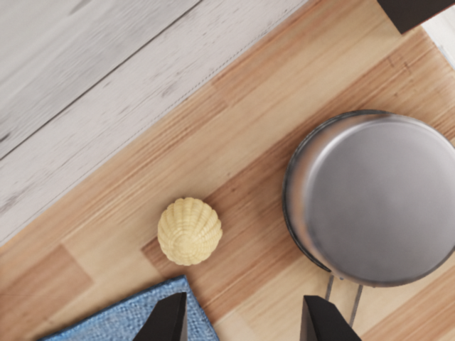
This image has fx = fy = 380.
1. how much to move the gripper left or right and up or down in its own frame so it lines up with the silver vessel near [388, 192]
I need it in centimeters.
7.3 cm to the right, 3.4 cm up
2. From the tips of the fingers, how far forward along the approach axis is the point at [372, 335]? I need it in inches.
approximately 2.1 in
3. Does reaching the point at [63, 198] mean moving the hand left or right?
left
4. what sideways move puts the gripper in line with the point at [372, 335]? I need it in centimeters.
7.9 cm to the right
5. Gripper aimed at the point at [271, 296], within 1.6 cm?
no
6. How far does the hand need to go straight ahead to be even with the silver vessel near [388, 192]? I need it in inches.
approximately 1.9 in
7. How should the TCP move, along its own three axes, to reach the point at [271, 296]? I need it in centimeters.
1.9 cm to the right, 3.4 cm down, 5.7 cm forward
